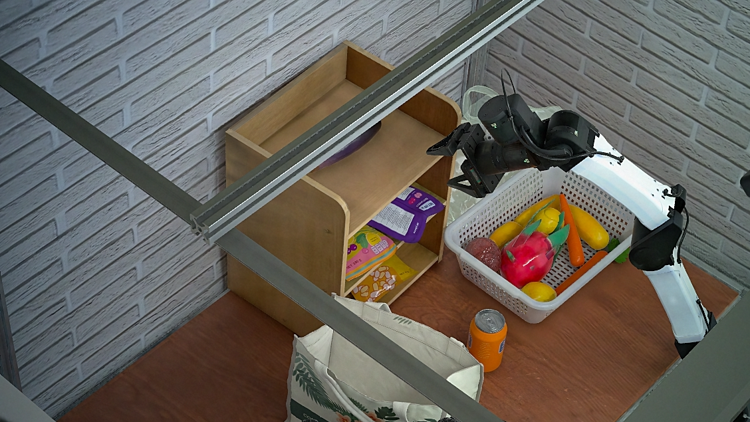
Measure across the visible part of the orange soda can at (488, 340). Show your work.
Real size ~ 6.5 cm
Edges: (468, 337), (504, 343)
Size in the image = sqrt((504 - 468)**2 + (343 - 337)**2) = 36 px
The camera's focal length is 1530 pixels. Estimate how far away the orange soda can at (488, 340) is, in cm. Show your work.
Distance = focal length * real size / size in the image = 1530 * 6.5 / 36 = 276.2 cm
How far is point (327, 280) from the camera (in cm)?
262.2
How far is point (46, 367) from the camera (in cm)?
255.3
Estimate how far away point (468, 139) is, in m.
2.466
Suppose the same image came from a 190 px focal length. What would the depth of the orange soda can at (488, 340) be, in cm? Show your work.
Distance = focal length * real size / size in the image = 190 * 6.5 / 36 = 34.3 cm
